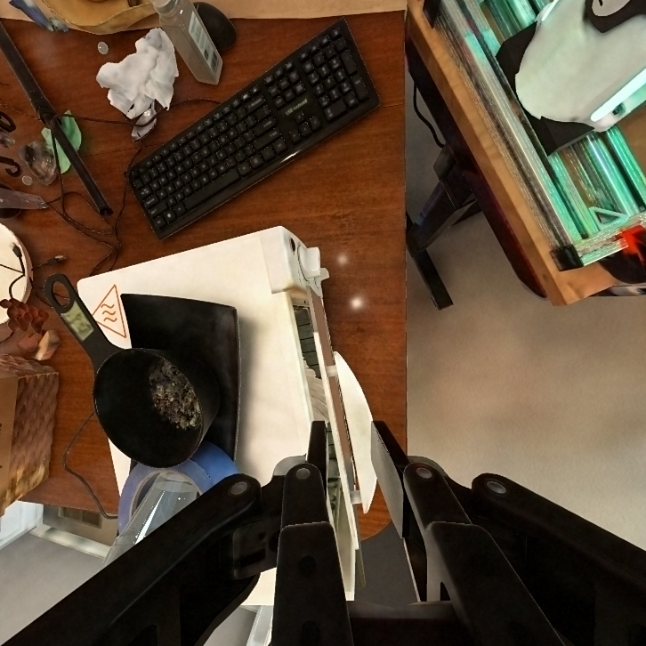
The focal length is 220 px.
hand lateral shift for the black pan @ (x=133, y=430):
Left by 16.3 centimeters
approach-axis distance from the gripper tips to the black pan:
6.2 centimeters
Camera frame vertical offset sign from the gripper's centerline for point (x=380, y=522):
Down
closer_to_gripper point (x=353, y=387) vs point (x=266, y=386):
Point (x=353, y=387)
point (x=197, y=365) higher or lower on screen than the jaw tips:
Higher
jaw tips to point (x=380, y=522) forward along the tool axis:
27.8 centimeters
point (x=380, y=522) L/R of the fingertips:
Right
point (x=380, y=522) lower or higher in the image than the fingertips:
Lower
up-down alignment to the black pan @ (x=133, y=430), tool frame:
Down by 2.7 centimeters
